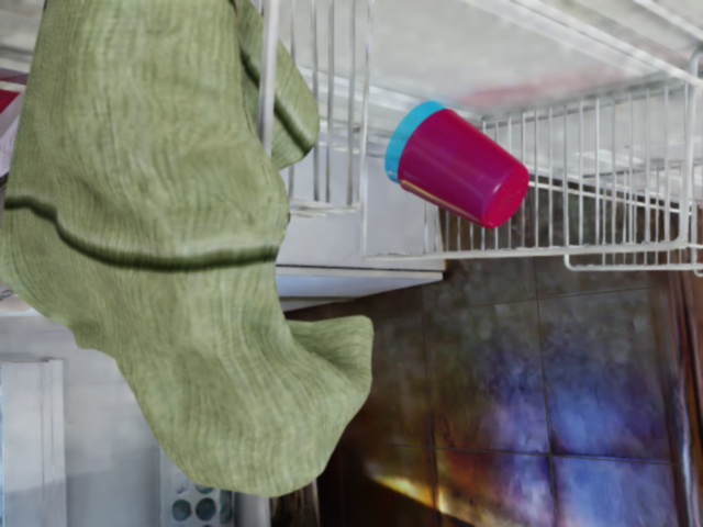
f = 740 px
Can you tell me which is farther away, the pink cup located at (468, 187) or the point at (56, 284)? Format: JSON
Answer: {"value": "pink cup located at (468, 187)"}
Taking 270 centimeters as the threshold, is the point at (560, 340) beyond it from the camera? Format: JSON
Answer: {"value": false}
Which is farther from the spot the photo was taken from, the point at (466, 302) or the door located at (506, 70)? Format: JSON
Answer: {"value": "point at (466, 302)"}
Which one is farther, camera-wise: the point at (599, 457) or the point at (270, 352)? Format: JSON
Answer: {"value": "point at (599, 457)"}
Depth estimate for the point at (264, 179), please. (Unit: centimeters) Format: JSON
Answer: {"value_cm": 21.3}
